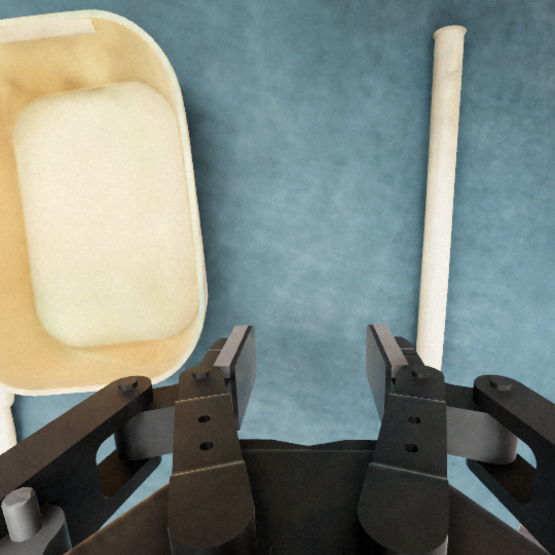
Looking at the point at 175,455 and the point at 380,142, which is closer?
the point at 175,455

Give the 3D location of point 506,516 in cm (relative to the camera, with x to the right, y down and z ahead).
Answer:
(15.1, 15.8, 25.6)

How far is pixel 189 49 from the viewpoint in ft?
0.766

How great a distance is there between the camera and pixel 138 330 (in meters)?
0.237

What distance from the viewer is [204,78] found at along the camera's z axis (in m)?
0.235

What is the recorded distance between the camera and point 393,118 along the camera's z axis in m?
0.236

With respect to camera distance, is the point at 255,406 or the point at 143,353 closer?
the point at 143,353

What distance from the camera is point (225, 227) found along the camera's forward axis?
242mm

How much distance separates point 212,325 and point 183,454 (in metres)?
0.177

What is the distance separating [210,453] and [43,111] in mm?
229

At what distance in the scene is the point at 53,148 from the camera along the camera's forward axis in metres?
0.228

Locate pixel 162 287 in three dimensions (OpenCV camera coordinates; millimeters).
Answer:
(-66, 6, 235)

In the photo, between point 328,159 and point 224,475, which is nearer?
point 224,475

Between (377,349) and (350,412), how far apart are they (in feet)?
0.454

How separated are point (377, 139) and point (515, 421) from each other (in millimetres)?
189

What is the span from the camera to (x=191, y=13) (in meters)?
0.232

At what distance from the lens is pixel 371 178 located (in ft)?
0.785

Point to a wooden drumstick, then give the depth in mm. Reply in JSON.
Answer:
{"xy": [435, 204], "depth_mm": 226}
